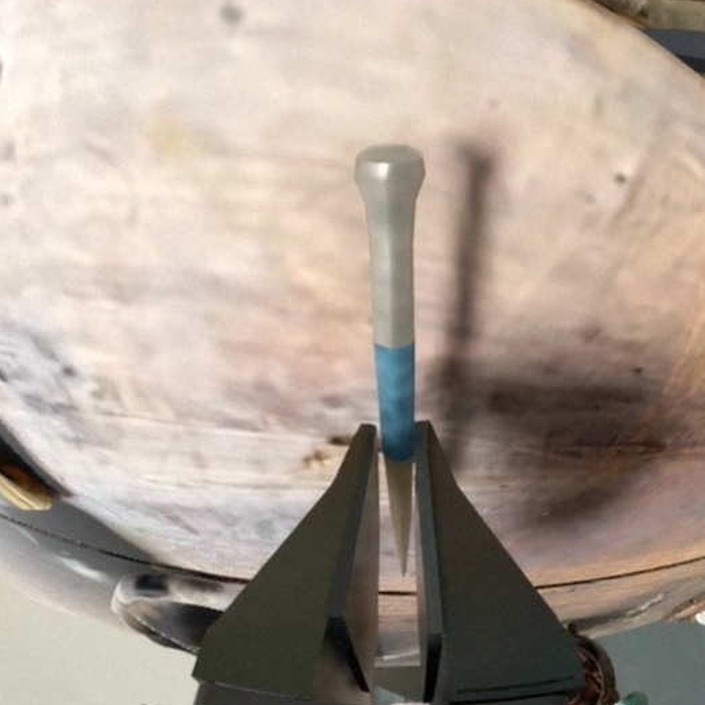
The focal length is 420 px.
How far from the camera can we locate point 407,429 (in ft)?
0.35

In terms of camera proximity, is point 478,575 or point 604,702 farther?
point 604,702

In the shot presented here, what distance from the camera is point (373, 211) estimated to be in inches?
2.69

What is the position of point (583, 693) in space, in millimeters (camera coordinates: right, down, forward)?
(283, 455, 357)

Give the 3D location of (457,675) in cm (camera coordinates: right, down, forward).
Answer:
(1.4, 5.1, 5.0)

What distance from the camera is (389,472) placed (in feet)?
0.40

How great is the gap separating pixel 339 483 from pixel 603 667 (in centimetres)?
59.2

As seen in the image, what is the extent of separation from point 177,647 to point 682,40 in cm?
94.1

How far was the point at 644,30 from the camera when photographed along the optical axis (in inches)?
13.92

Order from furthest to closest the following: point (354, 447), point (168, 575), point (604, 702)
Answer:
point (604, 702) → point (168, 575) → point (354, 447)

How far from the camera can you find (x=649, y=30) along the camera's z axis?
13.49 inches

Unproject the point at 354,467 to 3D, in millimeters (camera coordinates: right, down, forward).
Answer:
(0, 28, 101)

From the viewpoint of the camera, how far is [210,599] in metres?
0.26

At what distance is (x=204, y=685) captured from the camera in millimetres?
50

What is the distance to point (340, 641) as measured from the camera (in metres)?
0.07

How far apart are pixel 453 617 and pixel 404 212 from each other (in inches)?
2.76

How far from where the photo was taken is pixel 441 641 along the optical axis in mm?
59

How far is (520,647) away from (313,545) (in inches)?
1.75

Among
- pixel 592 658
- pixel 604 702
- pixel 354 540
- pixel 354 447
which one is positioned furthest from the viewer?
pixel 592 658

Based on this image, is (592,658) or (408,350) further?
(592,658)

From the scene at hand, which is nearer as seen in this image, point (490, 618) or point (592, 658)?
point (490, 618)
